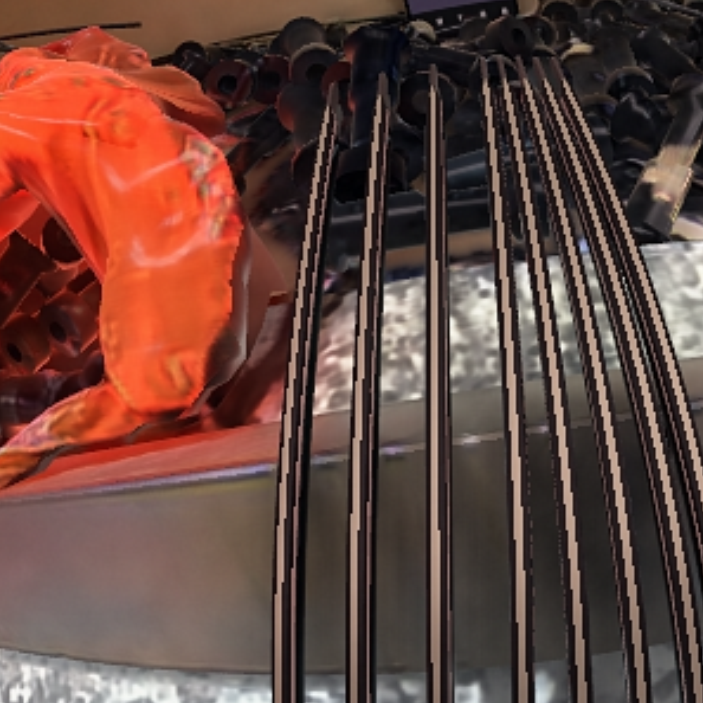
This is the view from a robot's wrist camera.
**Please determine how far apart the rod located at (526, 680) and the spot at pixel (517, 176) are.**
About 3.6 inches

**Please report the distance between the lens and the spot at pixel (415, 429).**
About 4.2 inches

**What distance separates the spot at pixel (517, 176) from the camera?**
About 4.1 inches

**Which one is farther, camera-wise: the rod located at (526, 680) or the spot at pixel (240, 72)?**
The spot at pixel (240, 72)

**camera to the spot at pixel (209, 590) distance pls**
About 4.4 inches

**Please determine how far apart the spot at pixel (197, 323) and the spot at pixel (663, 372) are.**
About 3.9 inches

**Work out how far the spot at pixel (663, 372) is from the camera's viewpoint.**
About 3.1 inches

